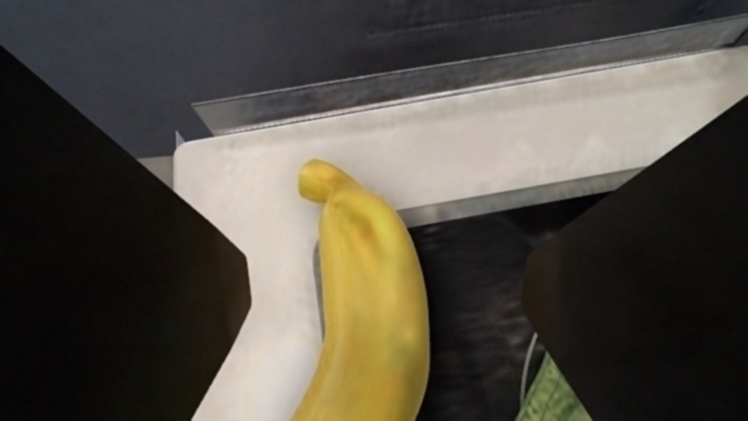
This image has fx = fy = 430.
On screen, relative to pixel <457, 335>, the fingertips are higher.
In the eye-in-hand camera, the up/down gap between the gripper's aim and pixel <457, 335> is 3.8 centimetres down.
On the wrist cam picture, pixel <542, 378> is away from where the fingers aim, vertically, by 4.4 centimetres down.
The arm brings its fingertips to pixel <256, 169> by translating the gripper 4.6 centimetres left, 0.2 centimetres up and 7.7 centimetres forward.
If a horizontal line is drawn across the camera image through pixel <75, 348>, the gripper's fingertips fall above it.
